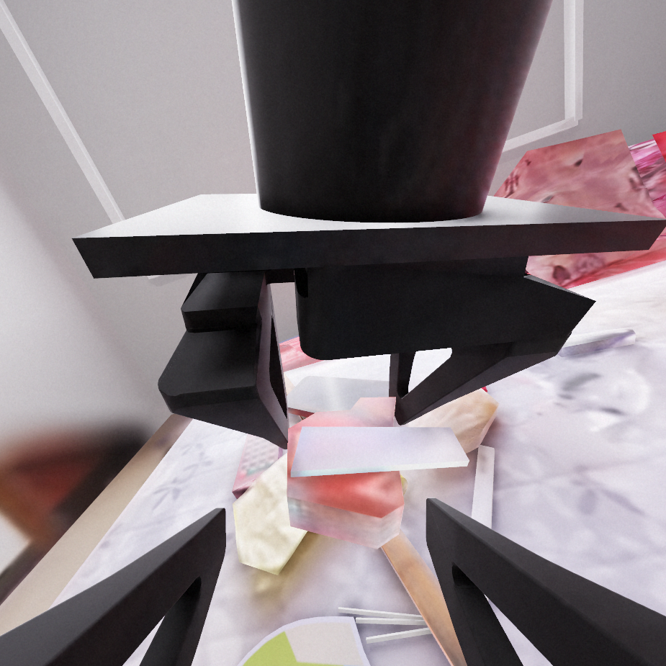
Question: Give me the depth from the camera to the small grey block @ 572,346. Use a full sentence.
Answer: The small grey block @ 572,346 lies at roughly 0.285 m from the camera.

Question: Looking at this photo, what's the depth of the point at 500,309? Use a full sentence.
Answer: The point at 500,309 lies at roughly 0.057 m from the camera.

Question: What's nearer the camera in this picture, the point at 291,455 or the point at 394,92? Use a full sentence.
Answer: The point at 291,455 and the point at 394,92 differ in depth, and the closer of them is the point at 394,92.

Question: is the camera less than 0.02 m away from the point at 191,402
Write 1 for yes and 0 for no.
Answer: 0

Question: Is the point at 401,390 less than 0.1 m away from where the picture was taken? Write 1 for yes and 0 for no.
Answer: 0

